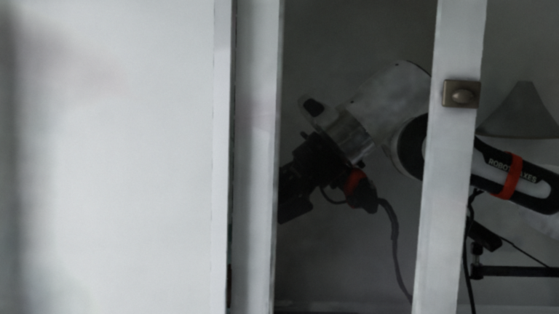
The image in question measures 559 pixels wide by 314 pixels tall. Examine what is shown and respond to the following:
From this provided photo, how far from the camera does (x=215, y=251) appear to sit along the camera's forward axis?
3.378 ft

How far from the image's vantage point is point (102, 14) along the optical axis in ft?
3.114

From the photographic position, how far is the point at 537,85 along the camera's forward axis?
7.463ft

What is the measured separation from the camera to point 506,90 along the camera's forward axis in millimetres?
2276

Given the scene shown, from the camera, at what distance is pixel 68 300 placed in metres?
1.043

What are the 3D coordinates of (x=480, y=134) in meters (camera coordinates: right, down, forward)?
(0.567, -0.063, 2.264)

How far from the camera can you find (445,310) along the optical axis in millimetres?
1052

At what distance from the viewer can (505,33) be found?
87.99 inches

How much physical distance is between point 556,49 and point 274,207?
1.477 m

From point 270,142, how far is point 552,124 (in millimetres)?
1457

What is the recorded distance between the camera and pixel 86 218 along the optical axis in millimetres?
1014

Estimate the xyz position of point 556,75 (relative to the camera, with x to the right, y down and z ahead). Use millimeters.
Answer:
(785, -230, 2269)

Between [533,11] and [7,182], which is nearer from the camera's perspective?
[7,182]

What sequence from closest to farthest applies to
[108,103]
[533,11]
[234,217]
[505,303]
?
[108,103] → [234,217] → [533,11] → [505,303]

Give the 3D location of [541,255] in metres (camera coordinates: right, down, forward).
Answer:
(0.789, 0.296, 2.406)

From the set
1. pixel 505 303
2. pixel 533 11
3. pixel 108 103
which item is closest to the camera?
pixel 108 103

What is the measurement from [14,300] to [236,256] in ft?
0.961

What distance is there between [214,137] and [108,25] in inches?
7.26

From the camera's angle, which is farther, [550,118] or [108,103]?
[550,118]

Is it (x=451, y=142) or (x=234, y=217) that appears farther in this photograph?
(x=234, y=217)

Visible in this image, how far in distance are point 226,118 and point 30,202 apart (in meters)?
0.270

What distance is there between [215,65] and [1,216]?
333 mm

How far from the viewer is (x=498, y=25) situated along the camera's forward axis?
2229 millimetres
